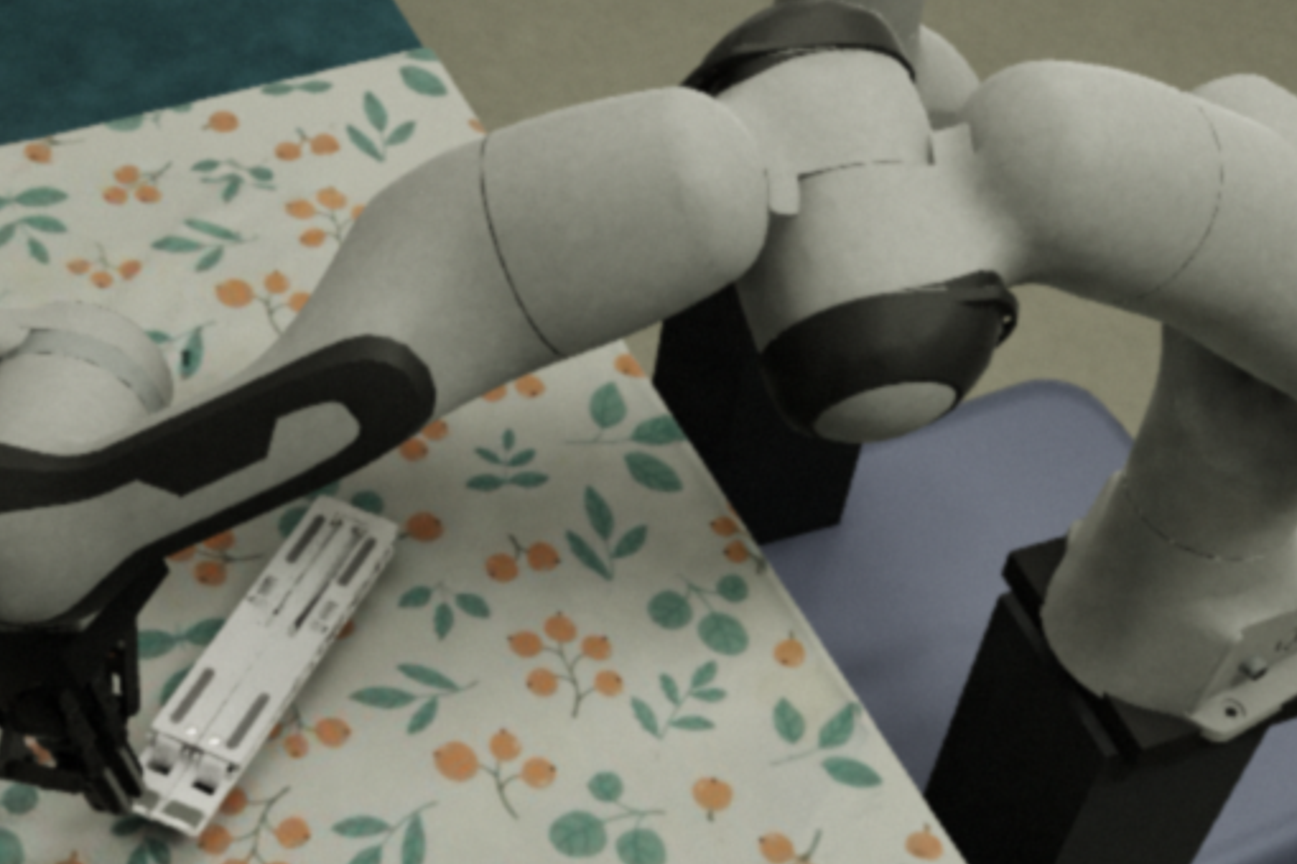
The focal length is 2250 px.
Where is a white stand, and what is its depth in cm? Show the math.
Position in the image: (233, 676)
Edges: (216, 635), (297, 691)
Span in the image = sqrt((297 - 216)^2 + (691 - 635)^2) = 98 px
True span: about 6.1 cm
Distance = focal length * true span / span in the image = 2250 * 6.1 / 98 = 140.1 cm
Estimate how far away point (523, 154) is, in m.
0.999
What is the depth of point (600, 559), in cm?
151.0
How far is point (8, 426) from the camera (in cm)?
104.1
